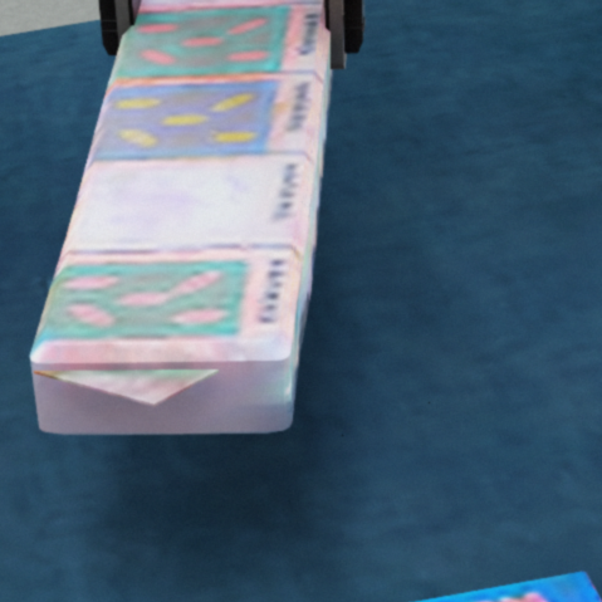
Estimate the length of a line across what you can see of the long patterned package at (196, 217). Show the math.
Real size ≈ 8.1 cm
Edge pixels: (75, 204), (317, 231)
Size in the image = √((317 - 75)² + (231 - 204)²) = 244 px
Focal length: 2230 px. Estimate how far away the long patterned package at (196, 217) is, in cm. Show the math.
Distance from the camera = focal length × real size / size in the image = 2230 × 8.1 / 244 = 74.0 cm
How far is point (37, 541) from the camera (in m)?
0.764
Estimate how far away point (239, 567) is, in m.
0.743
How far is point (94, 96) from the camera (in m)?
1.019
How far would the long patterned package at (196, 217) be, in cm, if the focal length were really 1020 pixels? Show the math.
Distance from the camera = focal length × real size / size in the image = 1020 × 8.1 / 244 = 33.9 cm
